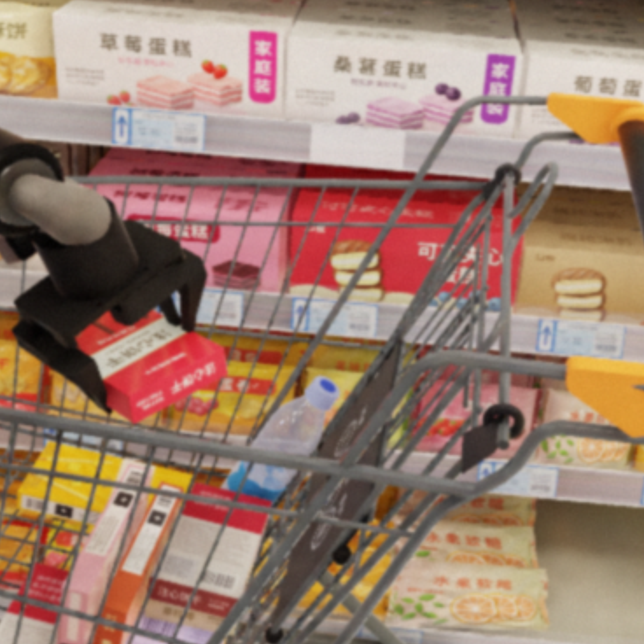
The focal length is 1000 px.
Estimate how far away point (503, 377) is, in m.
0.600
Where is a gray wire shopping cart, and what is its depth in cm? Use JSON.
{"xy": [357, 445], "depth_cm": 54.8}
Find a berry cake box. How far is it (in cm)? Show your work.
Position in the image: (240, 55)
Opposite edges: (166, 94), (173, 7)
Size in the image = sqrt((173 - 166)**2 + (94 - 7)**2) = 87 px
Physical size ~ 9.1 cm
Depth = focal length * physical size / size in the image = 1000 * 9.1 / 87 = 104.6 cm
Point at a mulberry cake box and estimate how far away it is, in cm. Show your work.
Position in the image: (315, 58)
Opposite edges: (287, 63), (519, 82)
Size in the image = sqrt((519 - 287)**2 + (82 - 63)**2) = 233 px
Physical size ~ 22.8 cm
Depth = focal length * physical size / size in the image = 1000 * 22.8 / 233 = 97.9 cm
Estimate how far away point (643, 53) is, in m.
1.007
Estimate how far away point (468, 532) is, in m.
1.290
